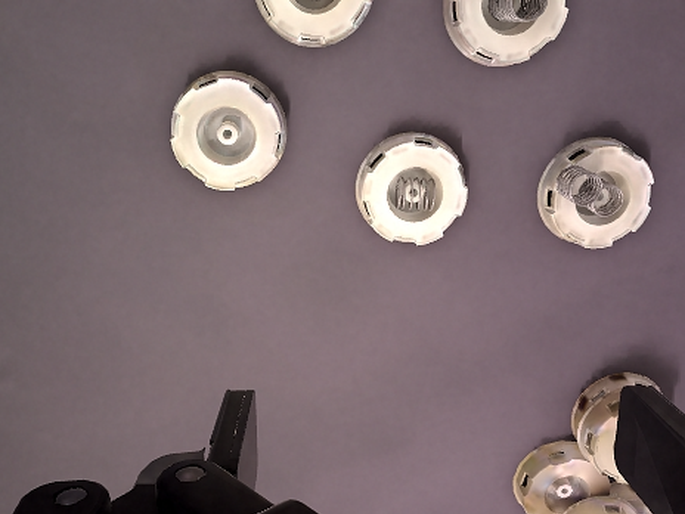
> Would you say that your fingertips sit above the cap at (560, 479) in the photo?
yes
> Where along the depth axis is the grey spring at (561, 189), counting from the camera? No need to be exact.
38 cm
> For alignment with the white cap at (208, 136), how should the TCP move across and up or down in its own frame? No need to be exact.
9 cm to the left, 6 cm up
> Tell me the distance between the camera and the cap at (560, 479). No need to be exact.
48 cm
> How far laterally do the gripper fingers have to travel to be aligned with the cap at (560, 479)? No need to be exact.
14 cm to the right
